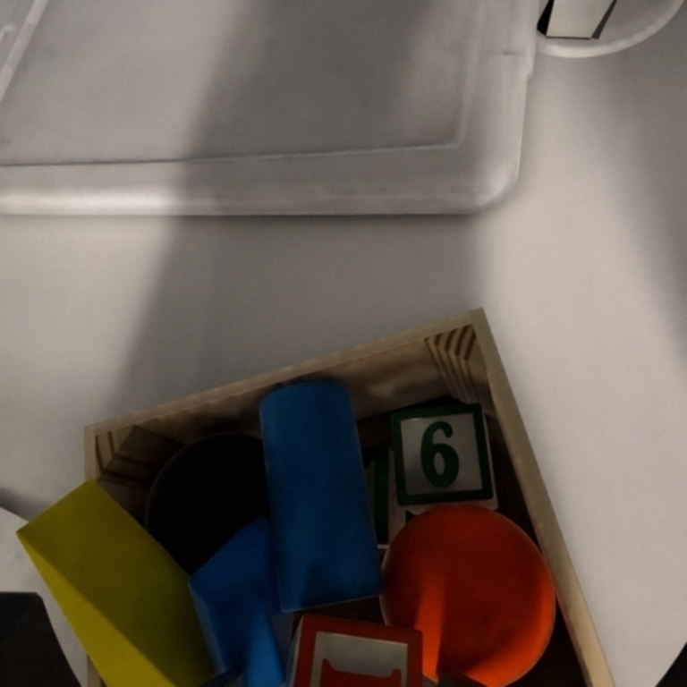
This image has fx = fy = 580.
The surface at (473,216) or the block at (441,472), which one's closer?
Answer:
block at (441,472)
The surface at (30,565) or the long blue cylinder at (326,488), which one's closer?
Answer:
long blue cylinder at (326,488)
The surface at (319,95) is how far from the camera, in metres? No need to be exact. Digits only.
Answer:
0.28
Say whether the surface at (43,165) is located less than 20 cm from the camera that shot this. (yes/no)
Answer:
no
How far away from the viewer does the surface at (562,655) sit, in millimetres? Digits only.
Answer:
178
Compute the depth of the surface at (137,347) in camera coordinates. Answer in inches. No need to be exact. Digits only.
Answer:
11
